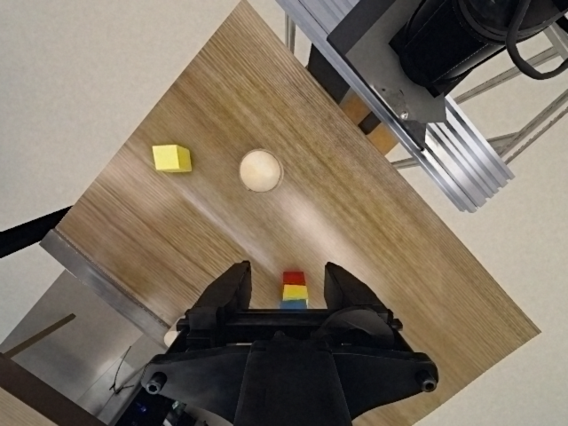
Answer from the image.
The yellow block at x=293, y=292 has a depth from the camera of 21.4 cm.
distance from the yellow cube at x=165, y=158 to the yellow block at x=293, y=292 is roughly 22.6 cm
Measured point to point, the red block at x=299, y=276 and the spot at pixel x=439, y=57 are 28.8 cm apart.
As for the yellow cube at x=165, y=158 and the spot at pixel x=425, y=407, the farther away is the spot at pixel x=425, y=407.
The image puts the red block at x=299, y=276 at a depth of 24.7 cm.
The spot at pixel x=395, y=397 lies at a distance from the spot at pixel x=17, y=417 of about 29.0 cm.
